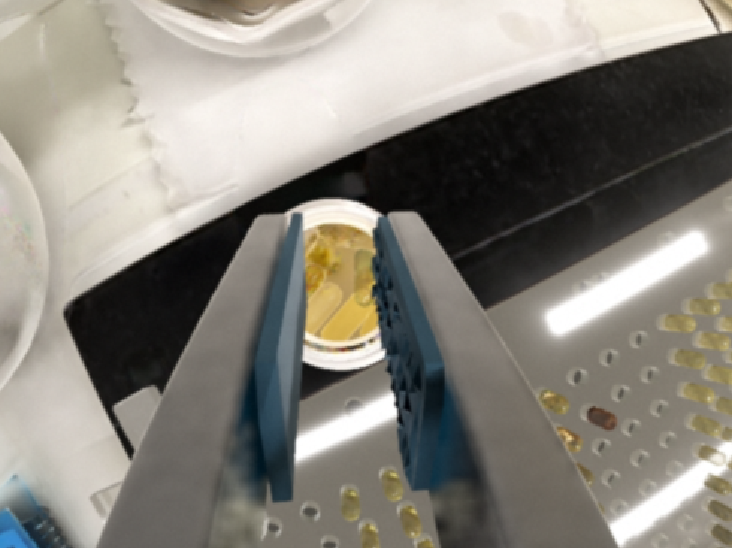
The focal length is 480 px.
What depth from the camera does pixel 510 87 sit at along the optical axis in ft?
0.72

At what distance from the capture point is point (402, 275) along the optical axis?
66 mm

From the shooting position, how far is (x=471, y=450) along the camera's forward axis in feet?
0.12

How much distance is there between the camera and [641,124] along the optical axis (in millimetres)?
206

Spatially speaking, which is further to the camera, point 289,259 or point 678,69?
point 678,69

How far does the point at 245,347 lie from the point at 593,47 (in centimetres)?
26.0

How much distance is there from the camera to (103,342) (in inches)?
7.27

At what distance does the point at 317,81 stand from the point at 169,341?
134mm

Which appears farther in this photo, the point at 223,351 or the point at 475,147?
the point at 475,147

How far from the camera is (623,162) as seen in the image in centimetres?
20.4

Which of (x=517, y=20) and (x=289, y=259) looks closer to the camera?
(x=289, y=259)

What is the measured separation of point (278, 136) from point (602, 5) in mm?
202

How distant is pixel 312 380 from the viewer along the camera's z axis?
189 millimetres

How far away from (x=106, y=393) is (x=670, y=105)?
306 mm

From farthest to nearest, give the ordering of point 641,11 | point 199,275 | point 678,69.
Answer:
point 641,11
point 678,69
point 199,275

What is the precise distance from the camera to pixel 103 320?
18.5cm

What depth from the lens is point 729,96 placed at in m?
0.21

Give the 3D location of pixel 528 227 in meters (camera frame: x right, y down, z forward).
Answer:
(0.069, -0.021, 0.198)

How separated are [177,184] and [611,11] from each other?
0.842 feet

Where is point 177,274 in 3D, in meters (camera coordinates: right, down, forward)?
(-0.078, -0.001, 0.188)

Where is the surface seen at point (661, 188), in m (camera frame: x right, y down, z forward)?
(0.144, -0.045, 0.204)

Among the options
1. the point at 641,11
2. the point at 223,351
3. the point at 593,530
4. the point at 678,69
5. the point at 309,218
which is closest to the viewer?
the point at 593,530

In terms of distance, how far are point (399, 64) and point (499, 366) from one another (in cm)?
20.4
